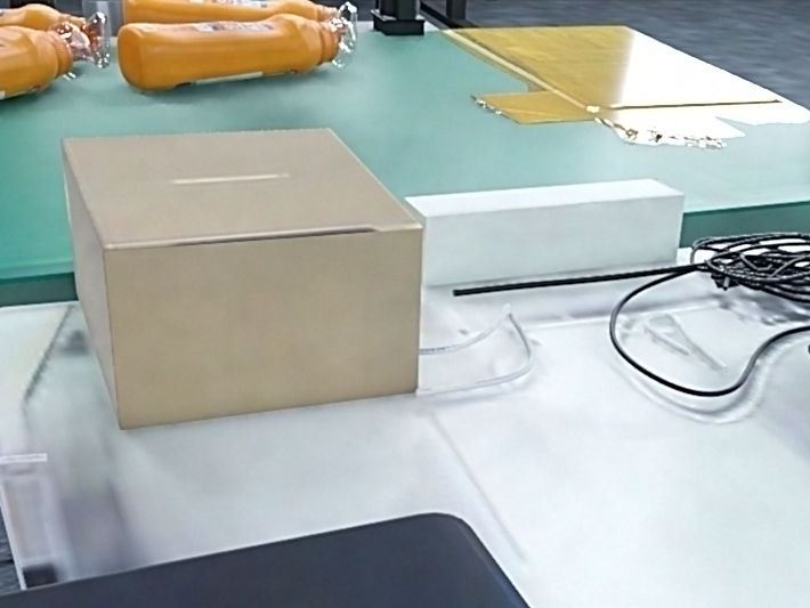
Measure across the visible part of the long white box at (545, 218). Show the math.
True size: about 8.0 cm
Opposite edges: (543, 187), (550, 272)
Apparent size = sqrt((550 - 543)^2 + (272 - 187)^2) = 85 px
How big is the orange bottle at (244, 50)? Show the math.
True size: about 27.1 cm
Opposite edges: (117, 59), (335, 45)
Apparent size = sqrt((335 - 117)^2 + (59 - 45)^2) = 218 px
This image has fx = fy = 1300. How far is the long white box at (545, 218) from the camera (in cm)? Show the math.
Depth = focal length * true size / apparent size = 1300 * 8.0 / 85 = 122.4 cm
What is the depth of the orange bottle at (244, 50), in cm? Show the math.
Depth = focal length * true size / apparent size = 1300 * 27.1 / 218 = 161.6 cm
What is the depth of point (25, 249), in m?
1.086
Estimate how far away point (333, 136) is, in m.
1.061
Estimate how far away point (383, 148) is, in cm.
141.4
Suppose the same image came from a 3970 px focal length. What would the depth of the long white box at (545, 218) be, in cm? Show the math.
Depth = focal length * true size / apparent size = 3970 * 8.0 / 85 = 373.6 cm
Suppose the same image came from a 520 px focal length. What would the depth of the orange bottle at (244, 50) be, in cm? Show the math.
Depth = focal length * true size / apparent size = 520 * 27.1 / 218 = 64.6 cm
